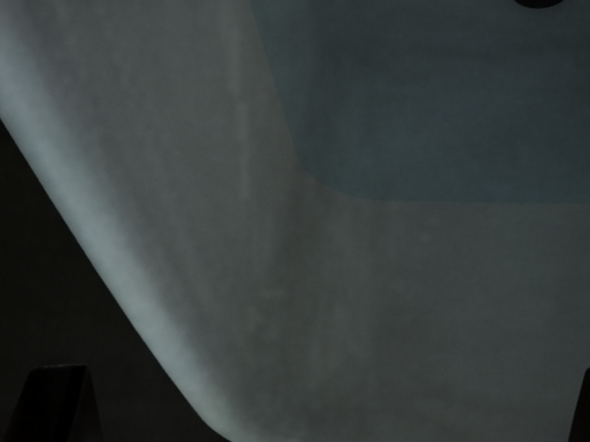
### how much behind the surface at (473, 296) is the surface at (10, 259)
7 centimeters

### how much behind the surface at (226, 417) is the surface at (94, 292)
11 centimeters

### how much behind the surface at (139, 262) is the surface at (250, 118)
7 centimeters

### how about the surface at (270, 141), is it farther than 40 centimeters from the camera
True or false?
False

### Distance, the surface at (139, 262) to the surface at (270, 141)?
10 centimeters

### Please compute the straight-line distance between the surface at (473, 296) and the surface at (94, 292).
17 centimeters

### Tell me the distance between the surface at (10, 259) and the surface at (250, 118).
18 centimeters

